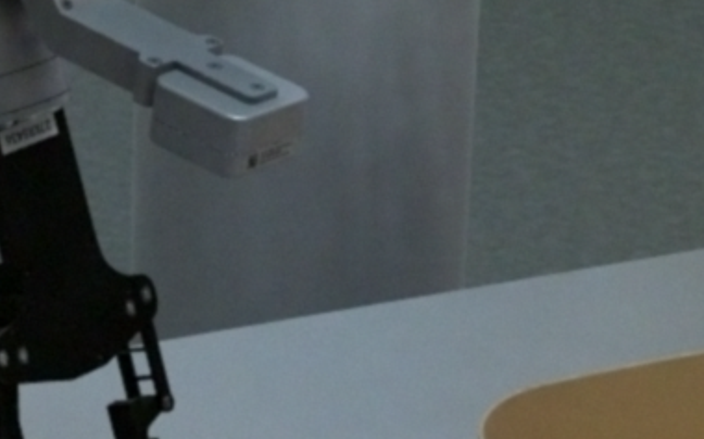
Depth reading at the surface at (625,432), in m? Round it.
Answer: 1.8 meters
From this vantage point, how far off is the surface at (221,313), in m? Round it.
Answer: 2.2 meters
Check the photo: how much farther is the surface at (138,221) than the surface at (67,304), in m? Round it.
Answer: 0.6 meters
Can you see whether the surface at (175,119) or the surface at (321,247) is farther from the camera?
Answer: the surface at (321,247)
